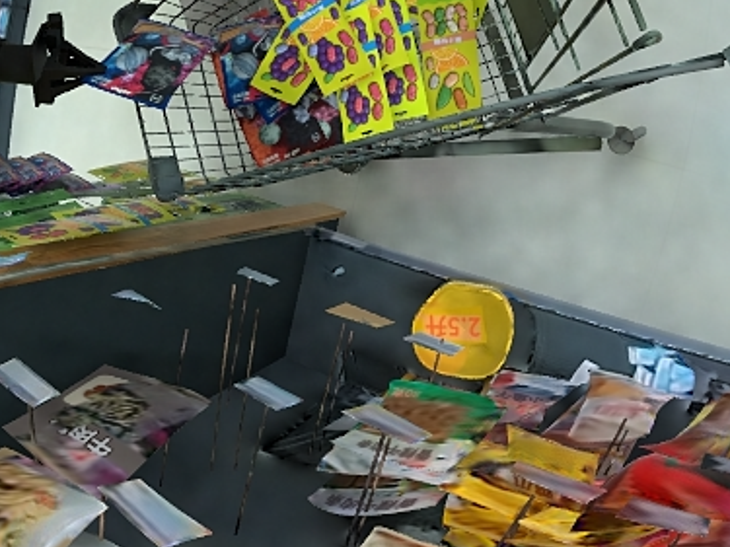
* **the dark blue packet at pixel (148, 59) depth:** 664 mm
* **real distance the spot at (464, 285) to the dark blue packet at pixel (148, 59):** 743 mm
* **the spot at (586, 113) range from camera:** 1175 mm
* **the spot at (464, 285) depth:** 1111 mm
